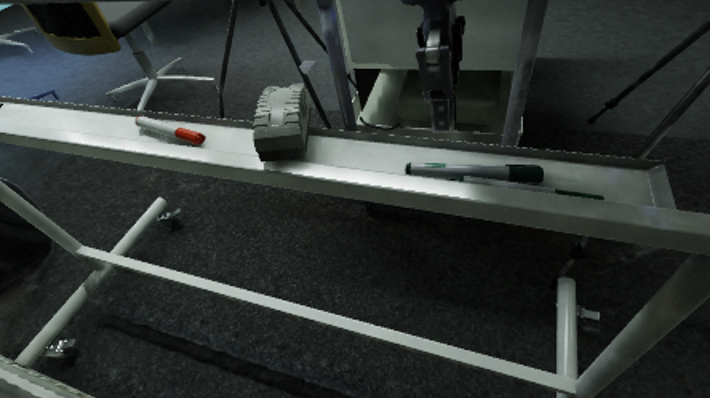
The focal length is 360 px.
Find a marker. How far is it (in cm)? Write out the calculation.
Position in the image: (437, 170)
Edges: (404, 168), (509, 173)
Span in pixels = sqrt((509 - 404)^2 + (173 - 168)^2) = 105 px
True span ≈ 11.1 cm
Distance from the camera = focal length * true span / span in pixels = 360 * 11.1 / 105 = 38.1 cm
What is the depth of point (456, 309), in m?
0.961
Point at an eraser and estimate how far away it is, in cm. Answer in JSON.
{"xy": [290, 107], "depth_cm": 42.7}
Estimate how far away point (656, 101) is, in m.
1.407
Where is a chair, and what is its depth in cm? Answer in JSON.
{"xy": [79, 32], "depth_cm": 152.6}
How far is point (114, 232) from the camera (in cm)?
133.3
